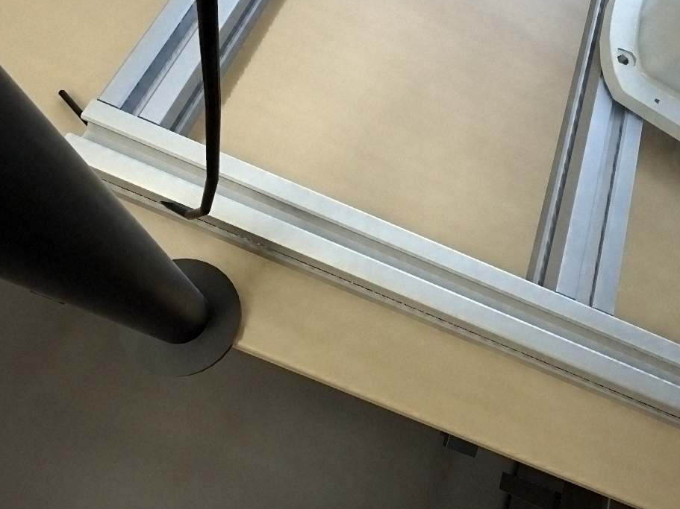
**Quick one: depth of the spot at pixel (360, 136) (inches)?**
12.0 inches.

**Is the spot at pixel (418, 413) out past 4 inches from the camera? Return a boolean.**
True

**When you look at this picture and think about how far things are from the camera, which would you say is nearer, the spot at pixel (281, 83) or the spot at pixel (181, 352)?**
The spot at pixel (181, 352).

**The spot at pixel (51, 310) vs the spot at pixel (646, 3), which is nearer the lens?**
The spot at pixel (646, 3).

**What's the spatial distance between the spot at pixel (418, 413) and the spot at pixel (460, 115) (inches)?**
8.4 inches.

